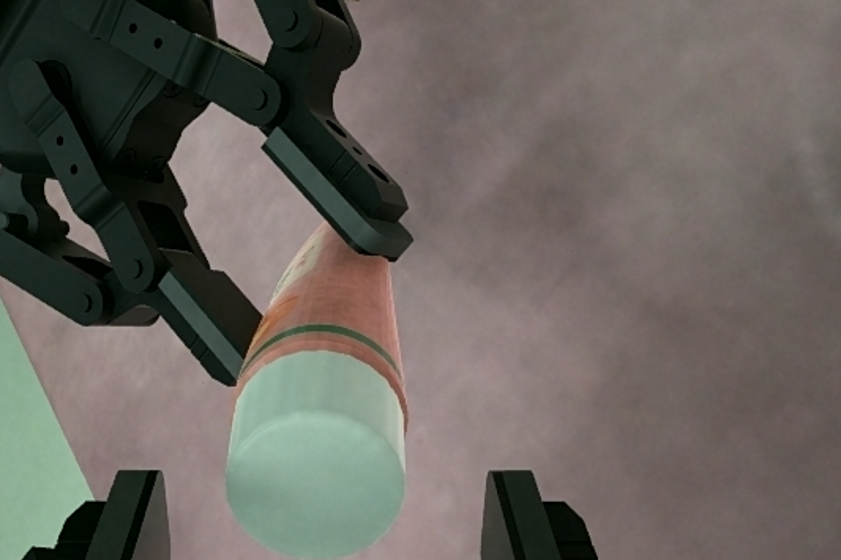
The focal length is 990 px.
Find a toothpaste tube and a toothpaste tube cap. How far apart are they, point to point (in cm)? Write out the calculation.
Toothpaste tube: pixel (340, 294), depth ≈ 20.4 cm
Toothpaste tube cap: pixel (287, 453), depth ≈ 16.7 cm
Gap across the image ≈ 3.1 cm
Depth gap = 20.4 - 16.7 = 3.7 cm
Straight-line distance = sqrt(gap across the image^2 + depth gap^2) = sqrt(3.1^2 + 3.7^2) = 4.8 cm
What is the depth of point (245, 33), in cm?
53.6
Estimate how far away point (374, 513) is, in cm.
17.3
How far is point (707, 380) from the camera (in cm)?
32.5
